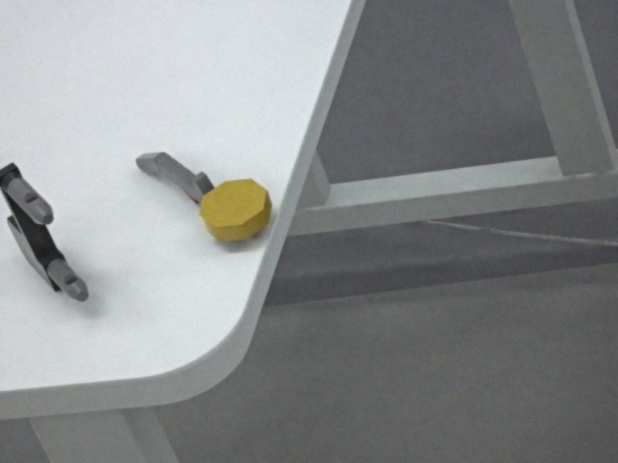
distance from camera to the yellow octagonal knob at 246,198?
Roughly 93.7 cm
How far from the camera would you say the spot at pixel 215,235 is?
Roughly 93.5 cm
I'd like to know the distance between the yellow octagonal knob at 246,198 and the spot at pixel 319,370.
Roughly 122.2 cm
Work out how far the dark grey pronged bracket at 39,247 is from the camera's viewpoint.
Roughly 94.7 cm
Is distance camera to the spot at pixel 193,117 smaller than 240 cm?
Yes
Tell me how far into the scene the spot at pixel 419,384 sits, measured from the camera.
Roughly 208.8 cm
